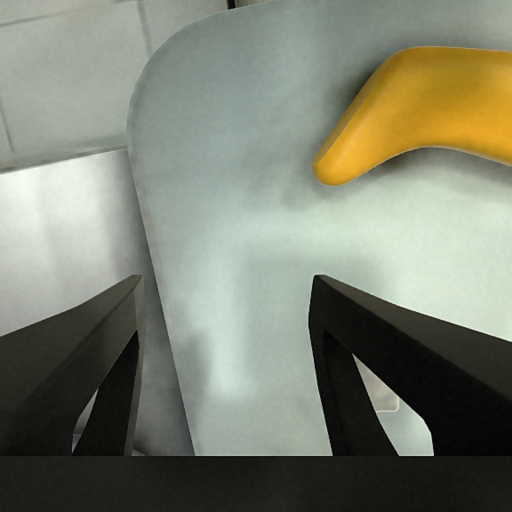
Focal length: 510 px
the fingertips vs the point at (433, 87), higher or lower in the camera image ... lower
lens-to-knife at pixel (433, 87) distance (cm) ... 13.7
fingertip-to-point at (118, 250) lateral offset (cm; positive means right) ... -3.8
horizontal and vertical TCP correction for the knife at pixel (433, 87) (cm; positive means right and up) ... (5.6, 4.2)
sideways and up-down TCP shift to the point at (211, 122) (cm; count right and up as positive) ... (-0.3, 2.9)
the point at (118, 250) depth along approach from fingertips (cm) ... 7.1
